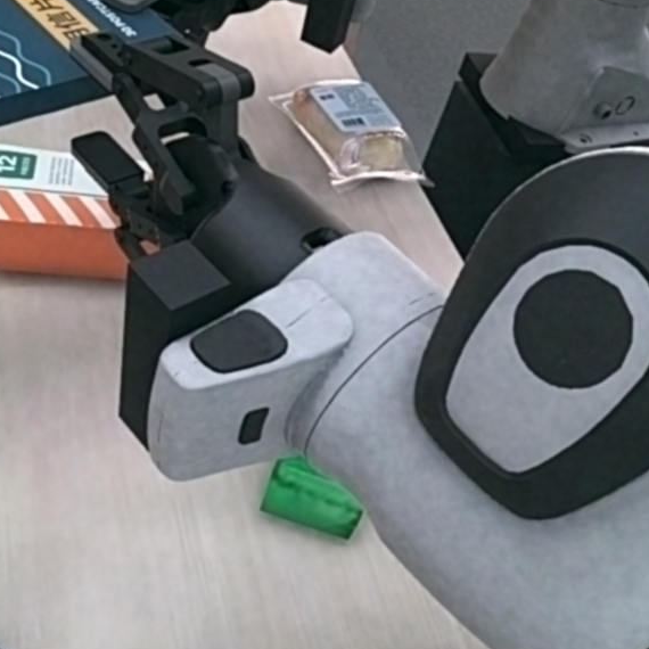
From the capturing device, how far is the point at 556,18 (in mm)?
808

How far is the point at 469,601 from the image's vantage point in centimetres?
26.3

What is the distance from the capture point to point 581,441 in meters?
0.22

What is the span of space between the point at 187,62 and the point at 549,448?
211mm

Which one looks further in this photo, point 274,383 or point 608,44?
point 608,44

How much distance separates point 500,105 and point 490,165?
0.207ft

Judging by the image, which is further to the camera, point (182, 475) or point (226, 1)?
point (226, 1)

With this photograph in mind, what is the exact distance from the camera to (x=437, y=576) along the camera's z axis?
0.883 ft

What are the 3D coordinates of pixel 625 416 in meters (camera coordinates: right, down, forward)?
(0.079, 0.024, 0.208)

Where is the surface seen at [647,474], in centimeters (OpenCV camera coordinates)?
(9.2, 4.3, 22.5)

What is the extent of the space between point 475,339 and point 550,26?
680mm

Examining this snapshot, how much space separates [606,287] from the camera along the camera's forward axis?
21.0cm

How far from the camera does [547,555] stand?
0.803 feet

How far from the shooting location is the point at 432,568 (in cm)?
27.0

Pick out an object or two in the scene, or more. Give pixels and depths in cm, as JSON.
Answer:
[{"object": "bread", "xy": [335, 111], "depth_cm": 74.8}]

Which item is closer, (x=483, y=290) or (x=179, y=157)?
(x=483, y=290)

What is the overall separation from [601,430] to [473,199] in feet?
2.43

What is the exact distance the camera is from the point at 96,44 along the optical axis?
366mm
